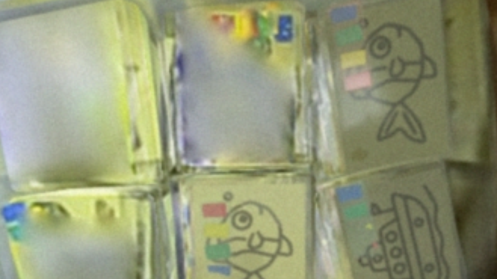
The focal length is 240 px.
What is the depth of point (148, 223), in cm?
17.4
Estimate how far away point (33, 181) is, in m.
0.169
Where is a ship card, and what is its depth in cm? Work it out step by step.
Position in the image: (413, 222)
Opposite edges: (338, 252), (455, 225)
Size in the image = √((455 − 338)² + (252 − 225)²) = 120 px
Actual size ≈ 9.1 cm
Distance = focal length × actual size ÷ size in the image = 240 × 9.1 ÷ 120 = 18.2 cm
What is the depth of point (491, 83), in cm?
15.0
